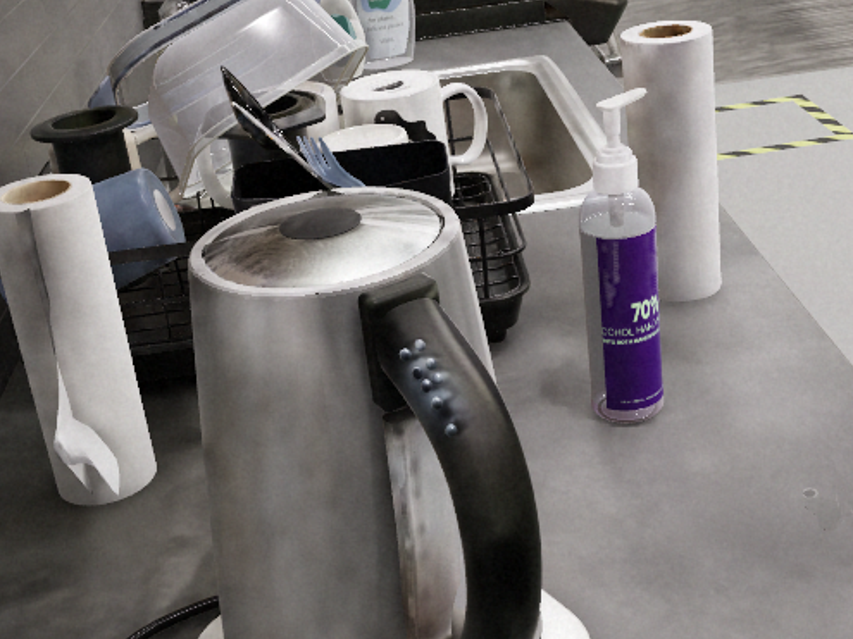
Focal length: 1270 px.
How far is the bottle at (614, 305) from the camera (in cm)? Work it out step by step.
Physical span ≈ 4.6 cm
Edges: (584, 307), (657, 304)
Span in the image = sqrt((657 - 584)^2 + (307 - 304)^2) = 73 px
Distance = focal length * physical span / span in the image = 1270 * 4.6 / 73 = 80.0 cm
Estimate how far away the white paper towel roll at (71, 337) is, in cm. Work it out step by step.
Physical span ≈ 21.3 cm
Edges: (32, 177), (113, 502)
Span in the image = sqrt((113 - 32)^2 + (502 - 177)^2) = 335 px
Distance = focal length * physical span / span in the image = 1270 * 21.3 / 335 = 80.7 cm
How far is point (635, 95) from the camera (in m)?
0.773
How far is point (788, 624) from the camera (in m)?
0.637
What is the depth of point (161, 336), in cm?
100.5
